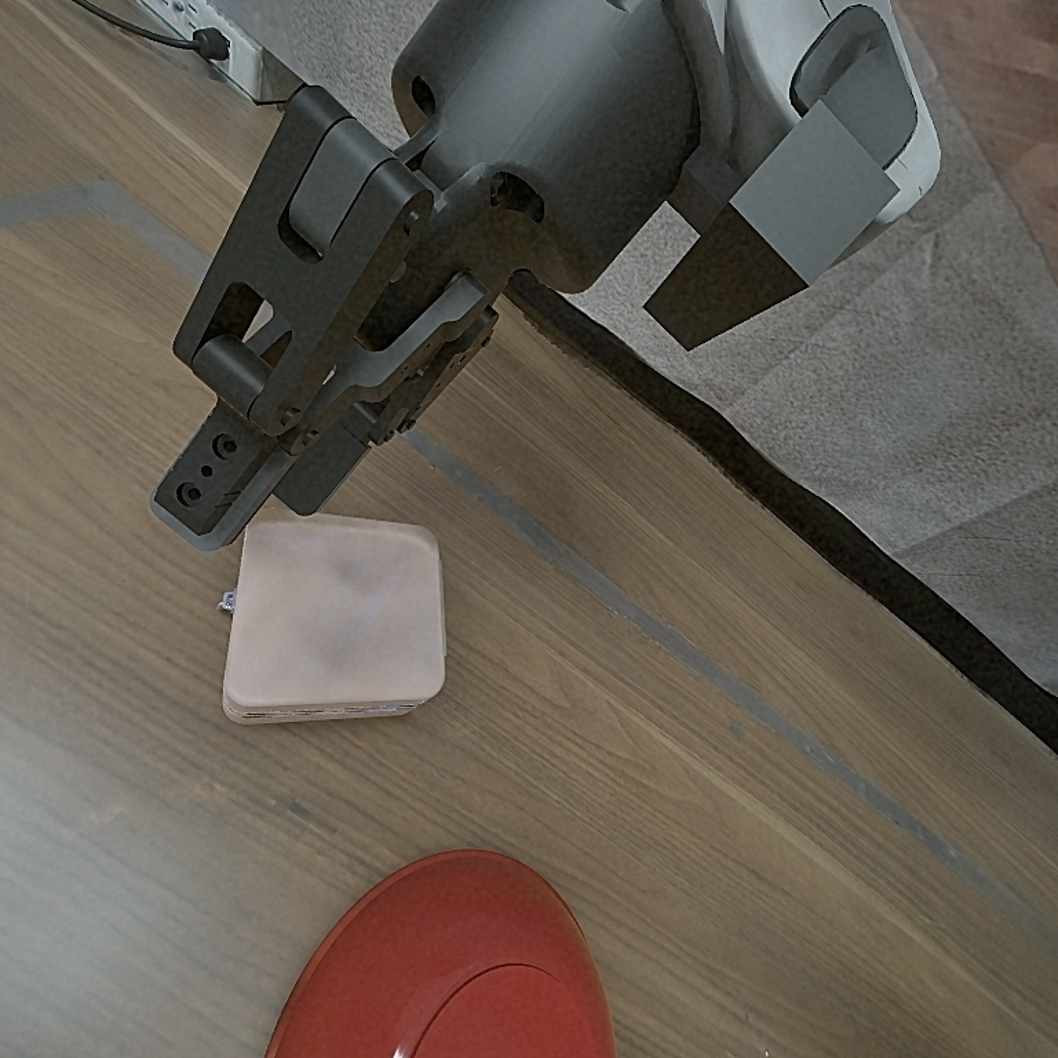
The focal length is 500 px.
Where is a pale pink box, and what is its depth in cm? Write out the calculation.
Position in the image: (310, 648)
Edges: (232, 617), (443, 604)
Size in the image = sqrt((443 - 232)**2 + (617 - 604)**2) = 211 px
Actual size ~ 9.8 cm
Distance = focal length * actual size / size in the image = 500 * 9.8 / 211 = 23.2 cm
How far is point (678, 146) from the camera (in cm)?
12.7
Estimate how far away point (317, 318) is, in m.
0.094
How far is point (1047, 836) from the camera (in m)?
0.545
